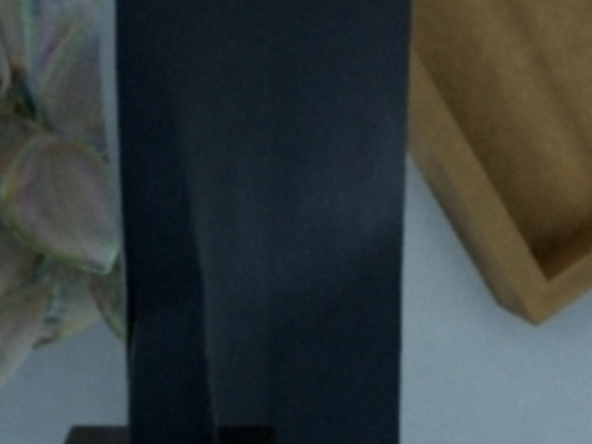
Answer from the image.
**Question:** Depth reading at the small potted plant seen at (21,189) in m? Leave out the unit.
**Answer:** 0.374

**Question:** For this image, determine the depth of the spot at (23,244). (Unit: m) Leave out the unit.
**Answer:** 0.374

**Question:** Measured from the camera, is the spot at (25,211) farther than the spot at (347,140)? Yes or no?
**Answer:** Yes.

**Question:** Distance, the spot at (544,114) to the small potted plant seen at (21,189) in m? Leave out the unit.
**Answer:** 0.152

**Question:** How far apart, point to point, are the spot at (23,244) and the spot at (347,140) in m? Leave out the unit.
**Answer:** 0.108

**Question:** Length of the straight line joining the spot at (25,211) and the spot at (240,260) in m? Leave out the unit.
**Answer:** 0.137

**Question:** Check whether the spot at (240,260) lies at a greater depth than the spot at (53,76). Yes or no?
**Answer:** No.

